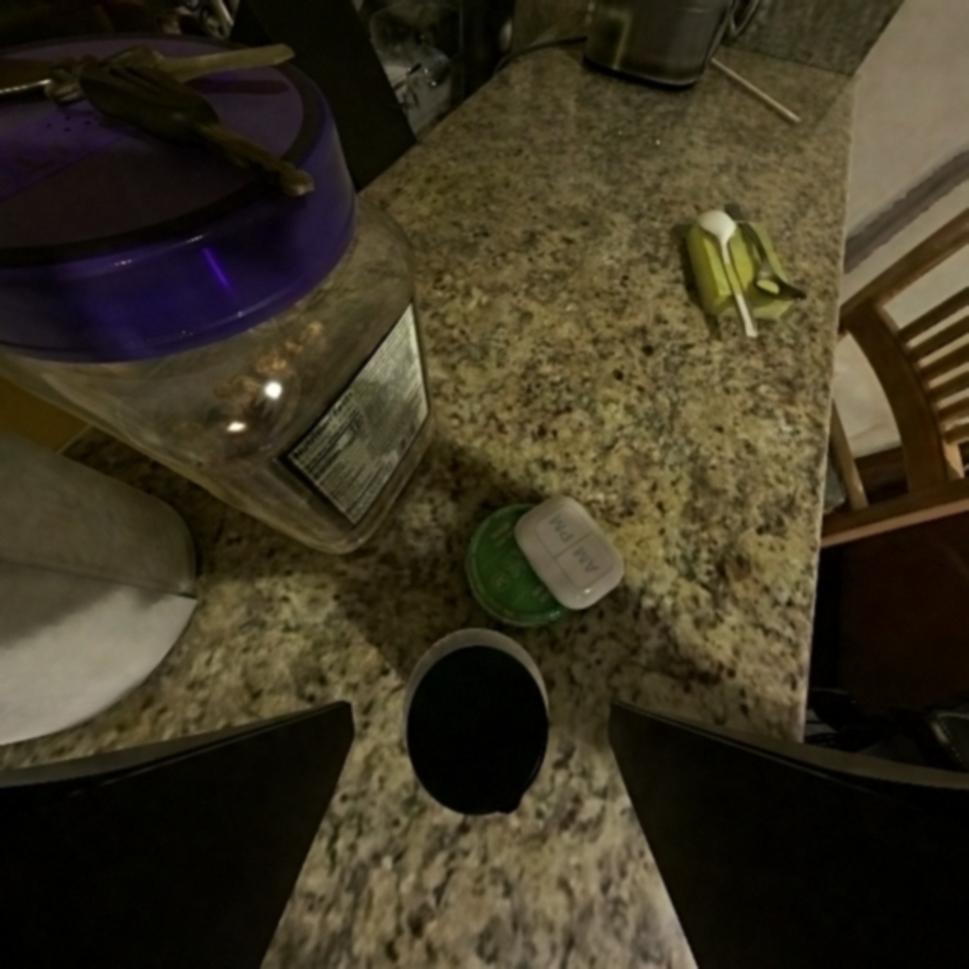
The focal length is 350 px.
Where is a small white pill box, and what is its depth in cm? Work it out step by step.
Position in the image: (570, 559)
Endpoints: (534, 508), (603, 596)
Size in pixels = √((603 - 534)² + (596 - 508)²) = 112 px
Physical size ≈ 5.8 cm
Distance from the camera = focal length × physical size / size in pixels = 350 × 5.8 / 112 = 18.1 cm
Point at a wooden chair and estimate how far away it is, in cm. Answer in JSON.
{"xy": [930, 442], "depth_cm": 58.0}
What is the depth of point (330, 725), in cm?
7.9
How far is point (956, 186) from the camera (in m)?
0.613
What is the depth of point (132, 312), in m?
0.076
